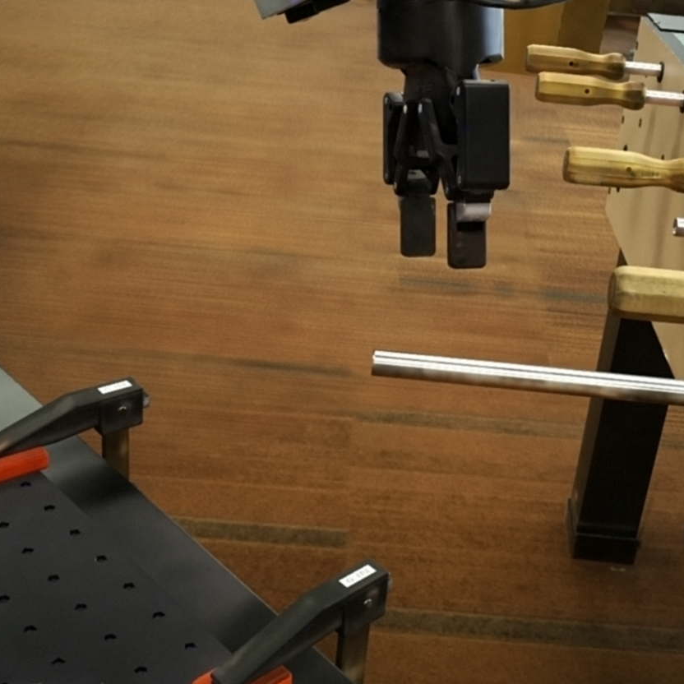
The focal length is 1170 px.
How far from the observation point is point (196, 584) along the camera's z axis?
577 mm

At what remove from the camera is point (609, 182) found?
3.584 ft

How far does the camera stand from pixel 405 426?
2.270m

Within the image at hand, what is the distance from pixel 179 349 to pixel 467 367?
183.4 cm

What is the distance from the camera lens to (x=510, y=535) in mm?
1971

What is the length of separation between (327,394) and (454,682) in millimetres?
828

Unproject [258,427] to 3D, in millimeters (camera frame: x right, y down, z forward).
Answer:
(-158, 161, 2223)

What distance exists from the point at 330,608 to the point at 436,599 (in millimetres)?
1340

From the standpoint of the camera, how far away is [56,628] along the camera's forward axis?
0.524 m

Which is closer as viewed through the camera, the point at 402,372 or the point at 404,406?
the point at 402,372

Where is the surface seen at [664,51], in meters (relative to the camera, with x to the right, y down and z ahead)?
(0.414, -0.373, 1.493)

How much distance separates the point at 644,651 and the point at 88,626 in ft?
4.507

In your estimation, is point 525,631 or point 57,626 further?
point 525,631

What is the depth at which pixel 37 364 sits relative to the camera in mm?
2373

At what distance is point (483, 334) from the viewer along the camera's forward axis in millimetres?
2670

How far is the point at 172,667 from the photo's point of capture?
0.508 meters

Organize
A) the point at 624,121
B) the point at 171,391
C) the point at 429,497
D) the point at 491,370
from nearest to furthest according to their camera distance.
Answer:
the point at 491,370 < the point at 624,121 < the point at 429,497 < the point at 171,391
